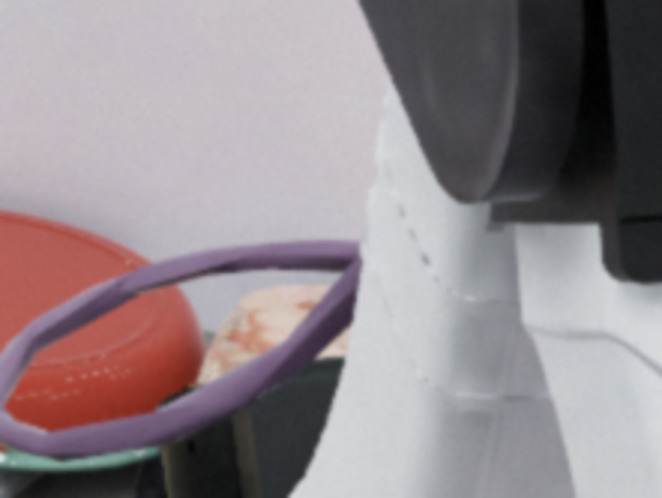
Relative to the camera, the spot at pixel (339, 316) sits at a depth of 77 cm.
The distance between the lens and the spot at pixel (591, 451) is 60 cm.
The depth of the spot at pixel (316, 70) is 135 cm.
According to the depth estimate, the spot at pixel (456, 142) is 60 cm from the camera.
